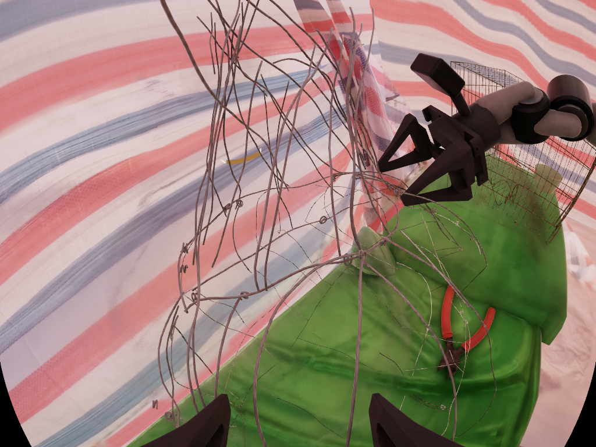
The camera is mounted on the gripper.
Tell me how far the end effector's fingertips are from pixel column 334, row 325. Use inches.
Pixel column 334, row 325 lies roughly 13 inches from the fingertips.
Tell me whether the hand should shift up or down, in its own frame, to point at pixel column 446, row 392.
For pointing at pixel column 446, row 392, the required vertical shift in the end effector's frame is down.
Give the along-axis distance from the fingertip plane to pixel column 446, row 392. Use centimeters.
The fingertips would draw even with pixel column 446, row 392 after a forward move of 16 centimeters.
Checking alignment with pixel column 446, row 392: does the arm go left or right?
With respect to the fingers, pixel column 446, row 392 is located on the right.
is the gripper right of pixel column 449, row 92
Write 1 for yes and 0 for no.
0
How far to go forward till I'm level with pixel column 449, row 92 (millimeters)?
The approach-axis offset between the TCP and pixel column 449, row 92 is 135 millimeters.
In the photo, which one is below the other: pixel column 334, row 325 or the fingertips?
The fingertips appear below pixel column 334, row 325 in the photo.
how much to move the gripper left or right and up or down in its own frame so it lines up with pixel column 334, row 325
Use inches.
The sideways and vertical offset from the gripper's axis to pixel column 334, row 325 is 2 inches right and 5 inches down.
